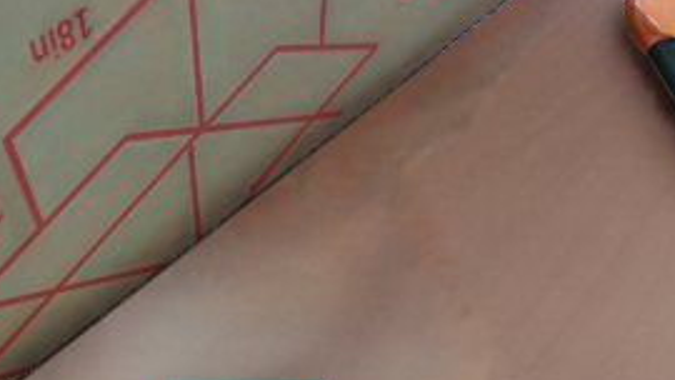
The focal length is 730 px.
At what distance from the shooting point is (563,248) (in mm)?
214

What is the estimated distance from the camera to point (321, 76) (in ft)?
0.711

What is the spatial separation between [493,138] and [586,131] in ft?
0.099

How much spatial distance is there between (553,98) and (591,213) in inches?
1.88

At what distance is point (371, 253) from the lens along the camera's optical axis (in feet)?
0.666

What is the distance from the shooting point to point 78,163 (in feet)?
0.503

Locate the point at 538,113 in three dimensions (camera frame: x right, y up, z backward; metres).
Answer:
(0.063, 0.023, -0.249)

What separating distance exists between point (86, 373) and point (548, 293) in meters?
0.122

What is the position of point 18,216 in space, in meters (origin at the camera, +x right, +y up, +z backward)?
(-0.067, -0.005, -0.146)

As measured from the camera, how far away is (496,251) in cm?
21.0

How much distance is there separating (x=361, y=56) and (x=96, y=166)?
0.100m

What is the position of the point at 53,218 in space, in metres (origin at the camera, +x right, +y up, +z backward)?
(-0.063, -0.006, -0.154)

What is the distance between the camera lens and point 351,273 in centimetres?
19.8

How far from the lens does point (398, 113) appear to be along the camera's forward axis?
0.790ft

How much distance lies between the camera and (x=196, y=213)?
0.198 m

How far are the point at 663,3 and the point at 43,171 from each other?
234 mm

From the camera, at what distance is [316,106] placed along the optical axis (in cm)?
22.2
